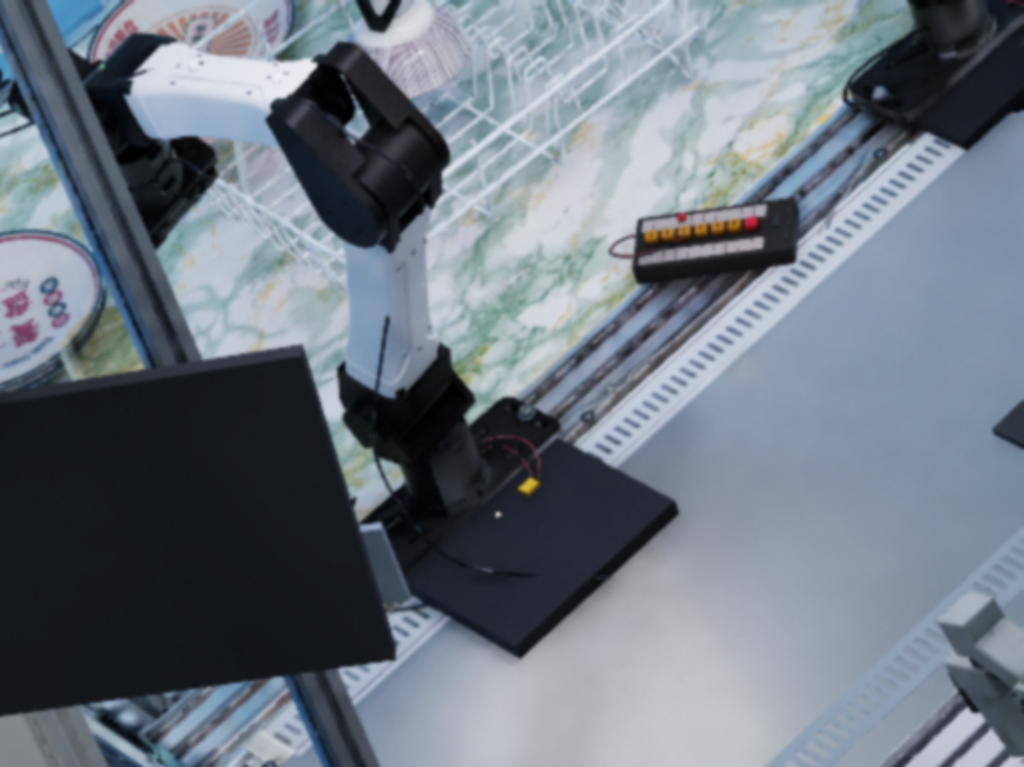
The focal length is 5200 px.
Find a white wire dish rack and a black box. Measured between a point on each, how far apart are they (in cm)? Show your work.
White wire dish rack: pixel (541, 149), depth ~ 433.0 cm
Black box: pixel (707, 245), depth ~ 425.5 cm
Offset in the image plane ~ 15.6 cm
Depth offset = 433.0 - 425.5 = 7.5 cm
Distance = sqrt(offset in the image plane**2 + depth offset**2) = sqrt(15.6**2 + 7.5**2) = 17.3 cm
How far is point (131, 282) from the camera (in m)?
3.452
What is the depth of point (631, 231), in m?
4.324
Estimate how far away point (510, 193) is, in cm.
440.4
